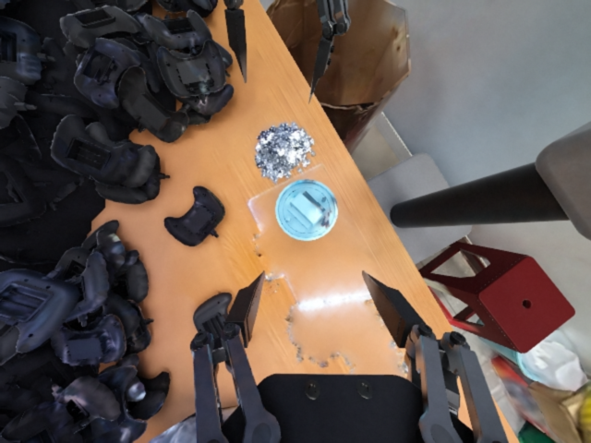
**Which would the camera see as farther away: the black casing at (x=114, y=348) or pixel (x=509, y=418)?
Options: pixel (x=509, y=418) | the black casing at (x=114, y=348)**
pixel (x=509, y=418)

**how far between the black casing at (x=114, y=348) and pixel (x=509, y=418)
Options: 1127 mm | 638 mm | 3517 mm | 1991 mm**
1991 mm

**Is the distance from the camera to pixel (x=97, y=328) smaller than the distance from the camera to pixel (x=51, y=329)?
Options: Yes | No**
No

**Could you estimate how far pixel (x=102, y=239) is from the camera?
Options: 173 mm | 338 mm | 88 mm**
338 mm

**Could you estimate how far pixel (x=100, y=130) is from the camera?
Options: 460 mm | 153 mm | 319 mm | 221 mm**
319 mm

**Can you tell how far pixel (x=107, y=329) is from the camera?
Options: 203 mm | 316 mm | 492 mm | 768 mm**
316 mm

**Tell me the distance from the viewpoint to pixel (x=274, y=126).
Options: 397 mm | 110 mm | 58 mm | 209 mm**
397 mm

